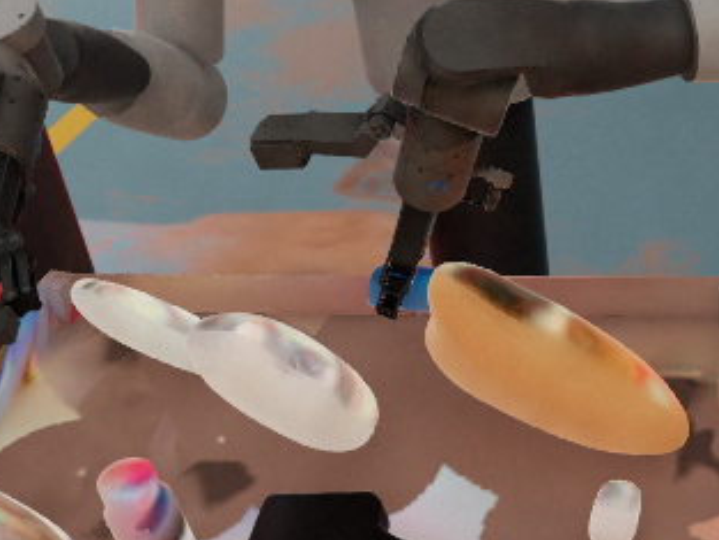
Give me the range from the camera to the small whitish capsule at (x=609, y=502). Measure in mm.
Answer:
941 mm.
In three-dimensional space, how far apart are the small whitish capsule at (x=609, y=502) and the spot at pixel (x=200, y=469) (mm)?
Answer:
343 mm.
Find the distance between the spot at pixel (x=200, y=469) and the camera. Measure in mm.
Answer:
1104 mm.
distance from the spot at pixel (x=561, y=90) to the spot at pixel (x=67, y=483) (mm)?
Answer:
509 mm.
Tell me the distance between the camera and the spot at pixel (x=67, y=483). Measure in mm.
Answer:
1117 mm.
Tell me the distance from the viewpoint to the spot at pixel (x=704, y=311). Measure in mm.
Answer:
1145 mm.
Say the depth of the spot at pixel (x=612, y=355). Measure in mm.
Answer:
955 mm.
